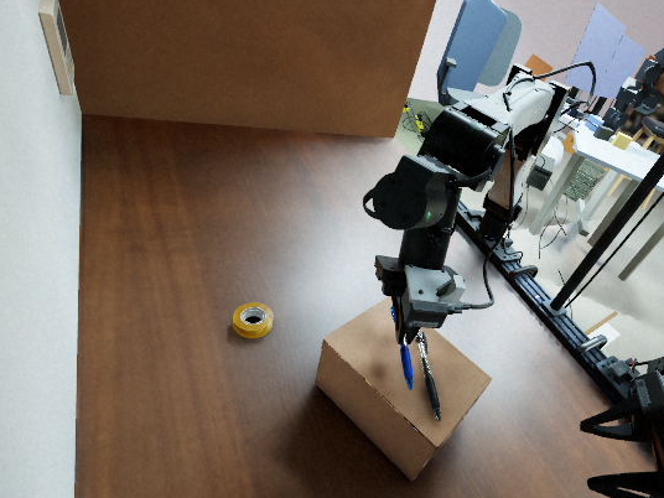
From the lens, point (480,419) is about 21 in away.
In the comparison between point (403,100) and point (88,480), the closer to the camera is point (88,480).
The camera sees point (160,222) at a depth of 31 in.
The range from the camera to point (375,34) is 41 in.
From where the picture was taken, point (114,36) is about 37 in away.
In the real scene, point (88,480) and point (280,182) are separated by 25 in, point to point.
